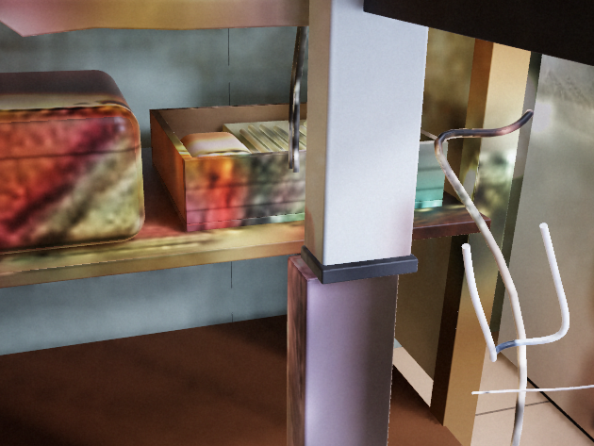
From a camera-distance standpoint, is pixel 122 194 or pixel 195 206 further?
pixel 195 206

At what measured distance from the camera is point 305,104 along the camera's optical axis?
1.162 m

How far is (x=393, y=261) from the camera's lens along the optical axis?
0.642m

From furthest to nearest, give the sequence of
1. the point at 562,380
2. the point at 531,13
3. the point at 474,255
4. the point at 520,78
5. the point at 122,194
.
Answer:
the point at 562,380 > the point at 474,255 > the point at 520,78 > the point at 122,194 > the point at 531,13

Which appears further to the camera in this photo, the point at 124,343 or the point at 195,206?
the point at 124,343

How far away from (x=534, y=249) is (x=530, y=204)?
0.089 metres

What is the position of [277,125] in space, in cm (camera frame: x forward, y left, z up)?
(108.2, 2.9, 14.6)

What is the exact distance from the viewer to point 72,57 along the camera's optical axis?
116.7 centimetres

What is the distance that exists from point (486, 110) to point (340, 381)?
1.416ft

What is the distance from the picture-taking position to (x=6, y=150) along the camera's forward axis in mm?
741

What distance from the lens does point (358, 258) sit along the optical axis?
63.9 cm

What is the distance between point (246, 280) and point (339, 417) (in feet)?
2.418

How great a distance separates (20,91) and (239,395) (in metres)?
0.594

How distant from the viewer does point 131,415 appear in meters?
1.121

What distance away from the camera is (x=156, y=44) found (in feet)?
3.948

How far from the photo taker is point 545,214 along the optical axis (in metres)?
1.366

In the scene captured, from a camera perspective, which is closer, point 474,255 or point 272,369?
point 474,255

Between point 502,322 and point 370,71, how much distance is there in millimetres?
1076

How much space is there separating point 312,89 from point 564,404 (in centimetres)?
99.9

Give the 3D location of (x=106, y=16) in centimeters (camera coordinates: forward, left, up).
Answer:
(56.4, 15.0, 16.2)

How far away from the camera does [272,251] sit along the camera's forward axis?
2.792ft

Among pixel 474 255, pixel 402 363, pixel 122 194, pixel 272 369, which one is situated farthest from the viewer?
pixel 402 363

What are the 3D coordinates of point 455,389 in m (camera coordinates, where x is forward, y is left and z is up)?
(1.091, -0.241, -0.253)
